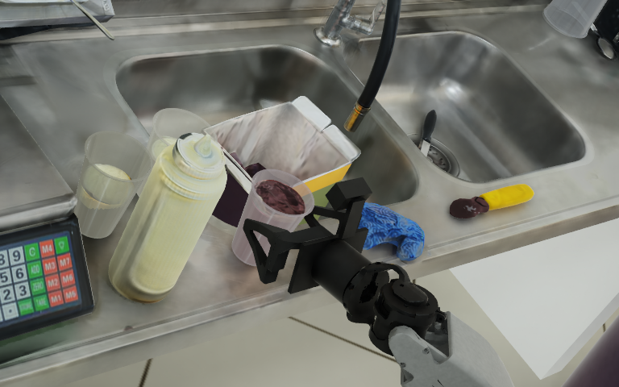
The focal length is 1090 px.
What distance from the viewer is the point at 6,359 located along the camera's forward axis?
1.077m

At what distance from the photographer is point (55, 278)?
109.3 centimetres

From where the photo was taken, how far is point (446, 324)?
1.213m

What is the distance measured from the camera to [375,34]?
186.3 cm

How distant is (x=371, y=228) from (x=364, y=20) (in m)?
0.441

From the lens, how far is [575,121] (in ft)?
6.371

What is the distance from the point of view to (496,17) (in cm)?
211.3

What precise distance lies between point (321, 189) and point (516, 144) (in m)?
0.619

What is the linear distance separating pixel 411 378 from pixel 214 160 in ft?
1.023

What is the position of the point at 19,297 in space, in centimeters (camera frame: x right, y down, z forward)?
(-28.3, 10.2, 106.4)

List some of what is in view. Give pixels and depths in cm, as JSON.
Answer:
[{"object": "black handled knife", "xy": [427, 138], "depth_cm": 192.3}, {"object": "pale yellow squeeze bottle", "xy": [178, 226], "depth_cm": 112.0}]

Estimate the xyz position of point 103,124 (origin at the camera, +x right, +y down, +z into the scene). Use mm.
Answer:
(-264, -88, 1395)

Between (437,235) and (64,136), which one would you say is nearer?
(64,136)

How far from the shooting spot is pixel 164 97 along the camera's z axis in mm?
1631

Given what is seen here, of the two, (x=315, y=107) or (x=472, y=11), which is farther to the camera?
(x=472, y=11)

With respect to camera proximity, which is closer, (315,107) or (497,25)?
(315,107)

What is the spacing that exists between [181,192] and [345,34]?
799mm

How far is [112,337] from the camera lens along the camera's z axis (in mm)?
1143
